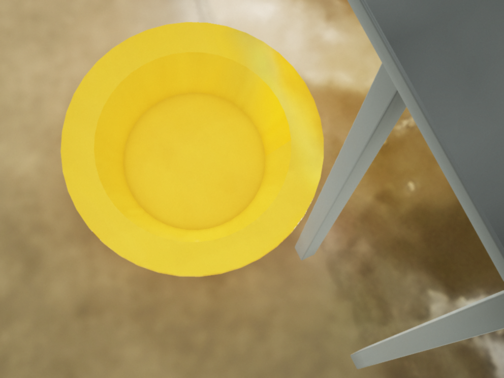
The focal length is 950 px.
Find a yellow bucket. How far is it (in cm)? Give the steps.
Location: (163, 134)
Opposite edges: (61, 149), (323, 149)
Apparent size = 323 - 61 = 262 px
True size ≈ 39.9 cm
Distance from the camera = focal length · true size / apparent size = 950 · 39.9 / 262 = 144.7 cm
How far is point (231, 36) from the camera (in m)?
1.493
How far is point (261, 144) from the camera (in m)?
1.551
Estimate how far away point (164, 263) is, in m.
1.410
